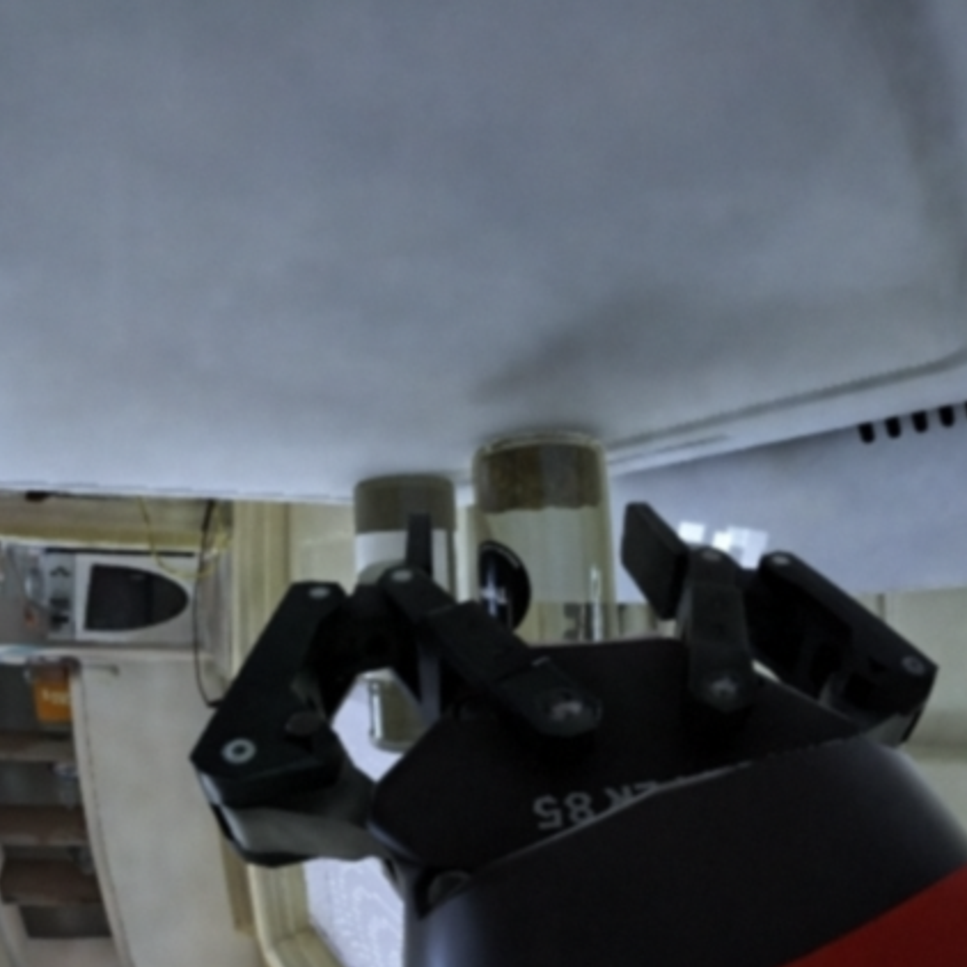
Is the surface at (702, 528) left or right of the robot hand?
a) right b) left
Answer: a)
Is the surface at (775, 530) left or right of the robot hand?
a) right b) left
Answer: a)
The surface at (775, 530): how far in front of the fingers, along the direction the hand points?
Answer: 0.013 m
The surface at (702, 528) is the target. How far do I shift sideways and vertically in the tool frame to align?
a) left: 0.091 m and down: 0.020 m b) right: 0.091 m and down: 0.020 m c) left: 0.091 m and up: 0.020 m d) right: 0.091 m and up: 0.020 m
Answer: b)
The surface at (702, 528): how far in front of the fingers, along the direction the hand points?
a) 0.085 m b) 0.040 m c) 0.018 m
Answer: b)
